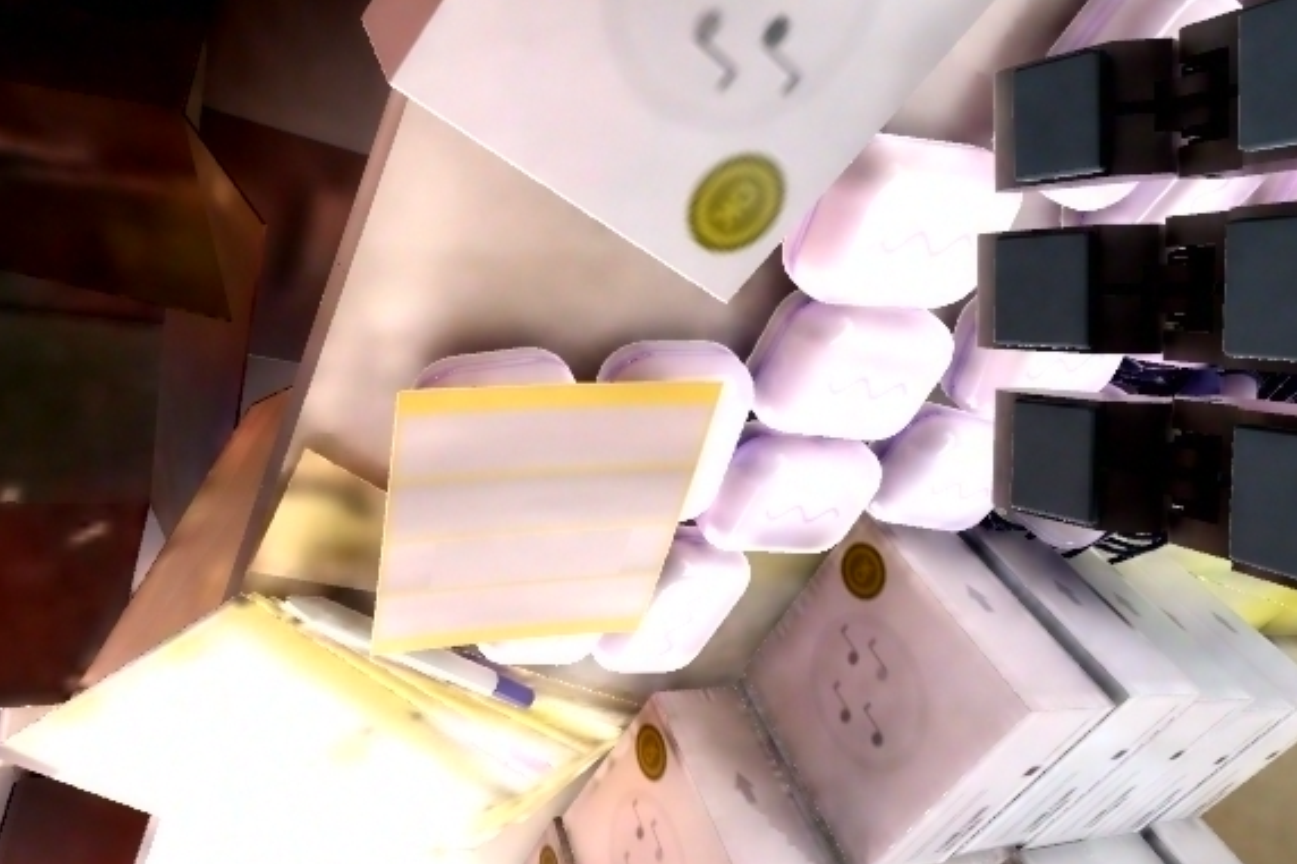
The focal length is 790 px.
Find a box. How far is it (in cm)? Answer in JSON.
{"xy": [921, 751], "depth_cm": 27.6}
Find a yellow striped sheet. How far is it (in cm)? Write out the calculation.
Position in the image: (529, 486)
Edges: (385, 521), (679, 513)
Size in the image = sqrt((679 - 385)^2 + (521 - 513)^2) = 294 px
True size ≈ 8.9 cm
Depth = focal length * true size / size in the image = 790 * 8.9 / 294 = 23.9 cm
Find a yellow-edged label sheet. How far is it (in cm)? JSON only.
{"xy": [277, 697], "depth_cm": 26.5}
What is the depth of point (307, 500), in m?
0.228
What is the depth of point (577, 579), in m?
0.246
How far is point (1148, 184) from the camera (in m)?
0.228
